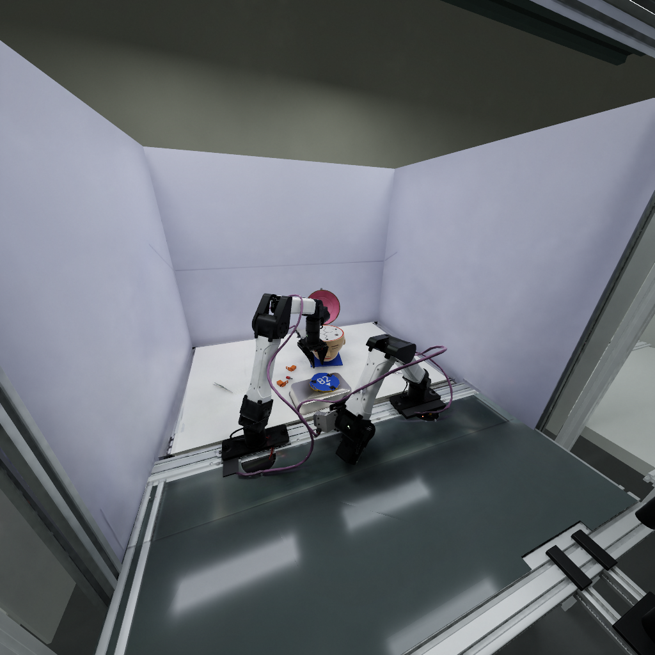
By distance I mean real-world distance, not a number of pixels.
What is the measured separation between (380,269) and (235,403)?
3.829ft

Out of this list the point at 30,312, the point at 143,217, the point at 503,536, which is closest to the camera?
the point at 30,312

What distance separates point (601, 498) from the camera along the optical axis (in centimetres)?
63.9

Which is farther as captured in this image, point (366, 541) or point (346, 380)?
point (346, 380)

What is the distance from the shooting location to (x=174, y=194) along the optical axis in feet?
3.566

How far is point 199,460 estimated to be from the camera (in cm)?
73.3

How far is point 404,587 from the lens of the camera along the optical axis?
1.569 ft

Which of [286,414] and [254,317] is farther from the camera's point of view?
[286,414]

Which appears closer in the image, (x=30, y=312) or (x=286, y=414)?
(x=30, y=312)

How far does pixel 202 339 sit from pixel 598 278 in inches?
63.75

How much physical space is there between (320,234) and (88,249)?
1.026 m

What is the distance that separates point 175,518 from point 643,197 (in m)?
1.323

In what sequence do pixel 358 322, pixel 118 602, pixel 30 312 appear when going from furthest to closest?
1. pixel 358 322
2. pixel 118 602
3. pixel 30 312

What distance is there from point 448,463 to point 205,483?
694 mm

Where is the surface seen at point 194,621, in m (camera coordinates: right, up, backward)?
(-0.238, -0.524, -0.435)

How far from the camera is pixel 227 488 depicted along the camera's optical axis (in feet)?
2.133

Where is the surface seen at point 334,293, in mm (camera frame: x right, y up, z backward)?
(47, 217, -1550)

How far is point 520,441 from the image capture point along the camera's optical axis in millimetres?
802

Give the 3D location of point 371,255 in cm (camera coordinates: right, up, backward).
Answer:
(27.5, 45.2, -153.1)

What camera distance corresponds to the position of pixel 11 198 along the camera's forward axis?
0.367m

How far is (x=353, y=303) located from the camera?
1627mm

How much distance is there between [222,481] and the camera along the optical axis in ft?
2.185

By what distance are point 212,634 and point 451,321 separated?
118.5 cm
